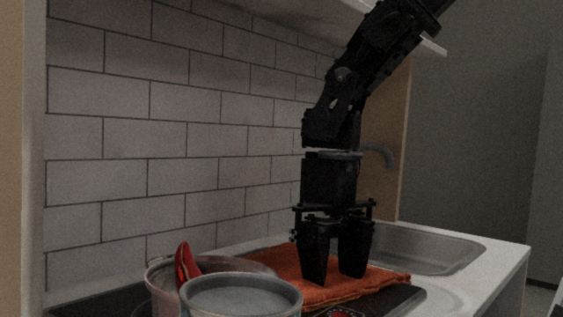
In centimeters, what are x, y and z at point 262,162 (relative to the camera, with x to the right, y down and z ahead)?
(-2.4, 0.5, 60.5)

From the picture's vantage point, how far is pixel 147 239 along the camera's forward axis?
46.3 cm

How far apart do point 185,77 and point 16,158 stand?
0.747 ft

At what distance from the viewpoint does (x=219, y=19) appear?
1.712 feet

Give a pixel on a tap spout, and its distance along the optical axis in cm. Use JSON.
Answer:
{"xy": [378, 148], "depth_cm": 74.0}

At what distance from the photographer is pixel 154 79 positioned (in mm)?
455

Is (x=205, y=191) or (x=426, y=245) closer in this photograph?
(x=205, y=191)

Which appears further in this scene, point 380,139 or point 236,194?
point 380,139

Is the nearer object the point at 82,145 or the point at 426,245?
the point at 82,145

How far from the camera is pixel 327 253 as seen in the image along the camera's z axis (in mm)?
391

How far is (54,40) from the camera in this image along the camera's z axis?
373mm

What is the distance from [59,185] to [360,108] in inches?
10.36

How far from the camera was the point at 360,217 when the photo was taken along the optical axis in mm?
427

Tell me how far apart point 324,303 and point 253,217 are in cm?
23.8

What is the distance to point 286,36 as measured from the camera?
24.69 inches

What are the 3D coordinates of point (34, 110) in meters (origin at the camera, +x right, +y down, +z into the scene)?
(-0.148, -0.029, 0.283)

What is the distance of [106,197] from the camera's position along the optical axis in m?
0.42

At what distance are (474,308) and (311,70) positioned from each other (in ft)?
1.29
